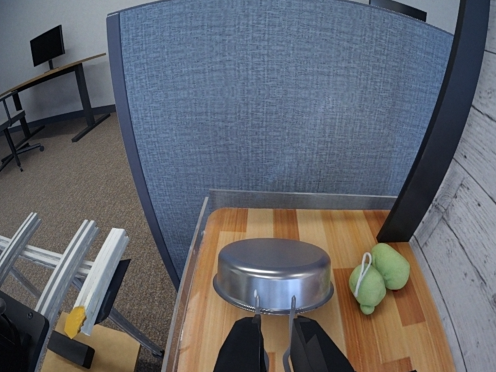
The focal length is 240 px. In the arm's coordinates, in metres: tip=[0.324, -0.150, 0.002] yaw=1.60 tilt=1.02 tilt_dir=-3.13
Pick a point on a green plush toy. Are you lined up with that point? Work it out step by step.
Green plush toy: pixel (377, 275)
Spot straight below the gripper: (268, 365)
Offset right in the image ≈ 0.095 m
Offset up in the image ≈ 0.063 m
Image right, in the arm's axes = (cos(yaw), sin(yaw)) = (cos(1.60), sin(1.60)) = (-0.029, 1.000)
Image up, in the arm's axes = (-sin(yaw), cos(yaw)) = (-1.000, -0.029)
Move = offset right × image right + offset up × image up = 0.095 × (-0.029, 1.000) + 0.063 × (-1.000, -0.029) = (-0.066, 0.093) m
New position = tip + move = (0.324, -0.150) + (-0.066, 0.093) = (0.258, -0.057) m
Distance to move = √((-0.066)² + 0.093²) = 0.114 m
Lined up (within 0.02 m)? 0.114 ≥ 0.02, so no
